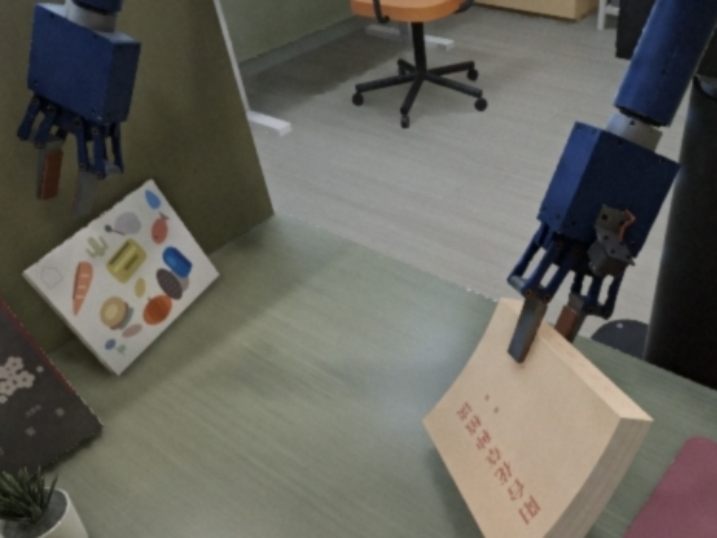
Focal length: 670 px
**How much deeper does the white illustrated board located at [136, 274] sit in the image than the beige book located at [523, 438]? A rough figure will do. Reply in plain English.**
The depth offset of the white illustrated board located at [136, 274] relative to the beige book located at [523, 438] is 38cm.

**Need the closer of point [509, 509] and point [254, 226] to the camera. Reply in plain English.**
Between point [509, 509] and point [254, 226], the one that comes first in depth is point [509, 509].

**What is the depth value of point [419, 435]? A rough figure will do. Reply in plain English.**
The camera sees point [419, 435] at a depth of 69cm.

